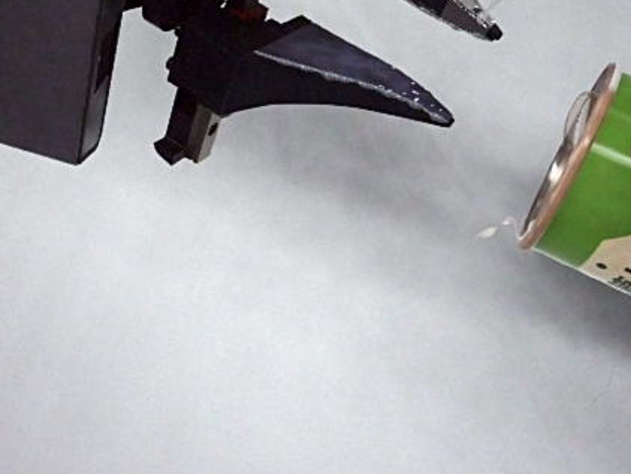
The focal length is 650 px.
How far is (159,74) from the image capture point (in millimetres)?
384

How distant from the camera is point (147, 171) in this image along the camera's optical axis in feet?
1.209

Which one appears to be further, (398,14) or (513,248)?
(398,14)

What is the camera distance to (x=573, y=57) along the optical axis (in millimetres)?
327

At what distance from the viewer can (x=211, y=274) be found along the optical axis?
343mm

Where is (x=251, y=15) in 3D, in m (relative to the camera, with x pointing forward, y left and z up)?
(0.218, 0.022, 0.076)

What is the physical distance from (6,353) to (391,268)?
213mm

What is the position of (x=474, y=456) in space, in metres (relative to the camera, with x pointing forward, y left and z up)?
(0.291, -0.071, -0.097)

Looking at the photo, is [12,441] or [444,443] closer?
[444,443]

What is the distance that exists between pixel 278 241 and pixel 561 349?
14.6 centimetres

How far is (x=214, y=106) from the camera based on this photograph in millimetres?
214

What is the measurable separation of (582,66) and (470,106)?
60 mm

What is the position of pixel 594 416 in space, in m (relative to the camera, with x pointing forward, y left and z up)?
(0.283, -0.121, -0.078)

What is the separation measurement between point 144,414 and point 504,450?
174mm

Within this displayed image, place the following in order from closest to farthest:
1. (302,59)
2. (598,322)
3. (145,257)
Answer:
(302,59), (598,322), (145,257)

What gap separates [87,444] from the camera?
33.5 centimetres

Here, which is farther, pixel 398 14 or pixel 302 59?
pixel 398 14

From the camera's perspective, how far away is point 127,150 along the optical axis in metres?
0.375

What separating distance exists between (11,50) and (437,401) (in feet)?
0.761

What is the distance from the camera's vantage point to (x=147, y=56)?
15.35 inches

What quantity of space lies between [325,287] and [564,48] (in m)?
0.176

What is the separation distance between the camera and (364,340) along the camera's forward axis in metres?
0.315

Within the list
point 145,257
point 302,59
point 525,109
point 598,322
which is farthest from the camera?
point 145,257
